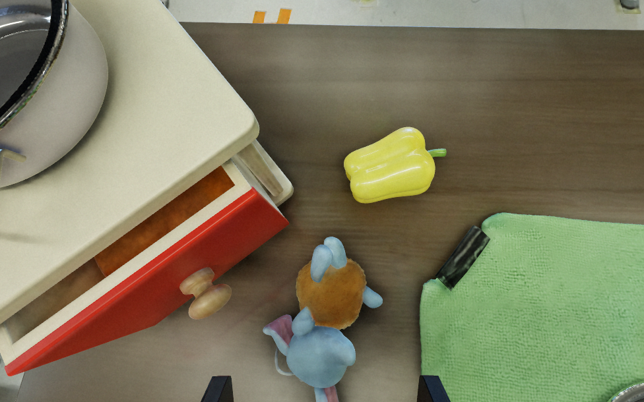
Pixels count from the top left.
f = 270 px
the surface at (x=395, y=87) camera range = 0.238 metres
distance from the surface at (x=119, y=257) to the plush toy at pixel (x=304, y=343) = 0.117 metres
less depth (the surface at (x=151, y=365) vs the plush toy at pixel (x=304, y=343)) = the plush toy at pixel (x=304, y=343)
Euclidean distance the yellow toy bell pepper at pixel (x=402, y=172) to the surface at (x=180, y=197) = 0.136 metres
